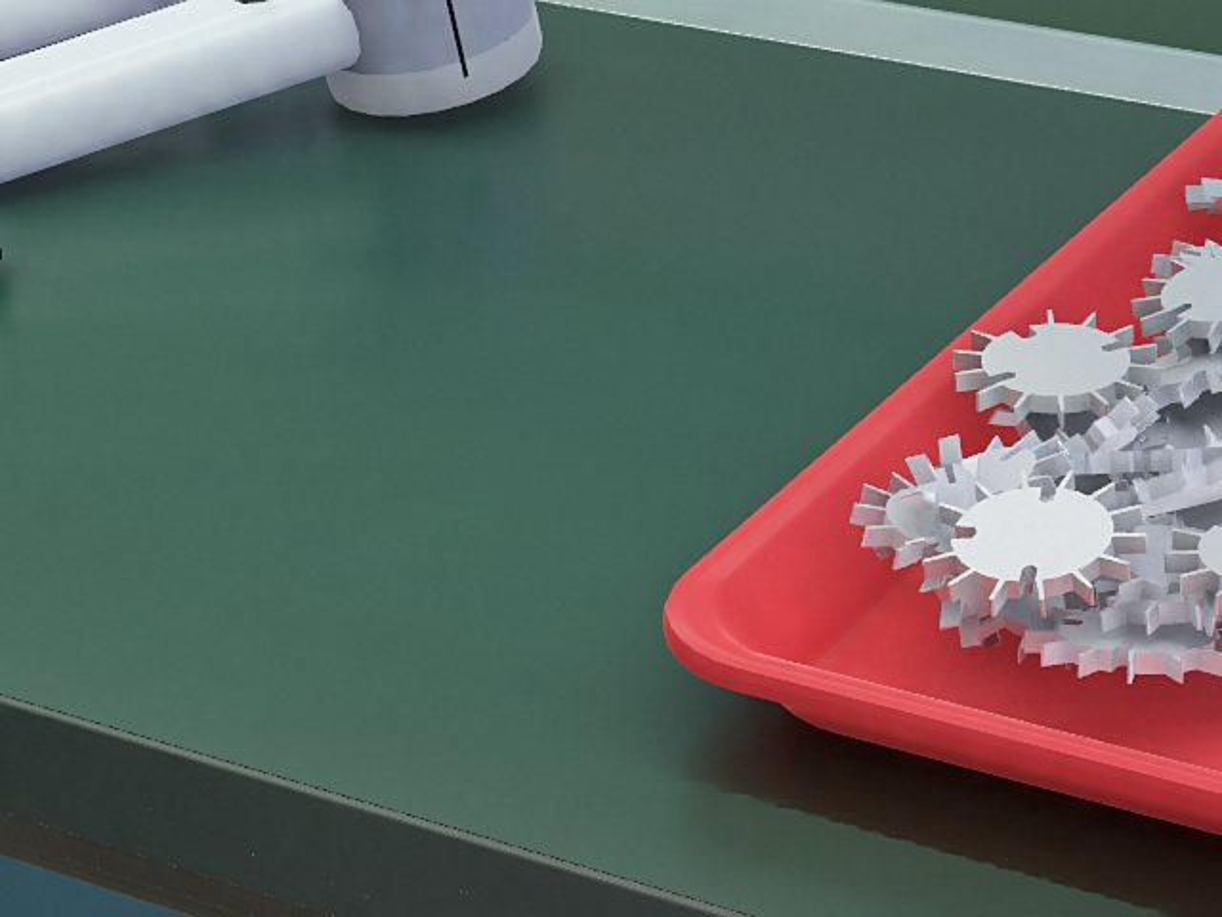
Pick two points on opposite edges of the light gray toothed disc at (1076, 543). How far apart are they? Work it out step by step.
Physical size ≈ 4.0 cm
Opposite edges: (950, 543), (1147, 543)
Size in the image = 1147 − 950 = 197 px
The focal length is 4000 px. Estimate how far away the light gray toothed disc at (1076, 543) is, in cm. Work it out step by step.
Depth = focal length × physical size / size in the image = 4000 × 4.0 / 197 = 81.2 cm
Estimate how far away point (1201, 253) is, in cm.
96.6
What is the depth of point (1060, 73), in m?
1.141
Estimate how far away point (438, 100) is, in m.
1.132
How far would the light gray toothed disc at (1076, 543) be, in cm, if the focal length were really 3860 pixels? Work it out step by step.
Depth = focal length × physical size / size in the image = 3860 × 4.0 / 197 = 78.4 cm
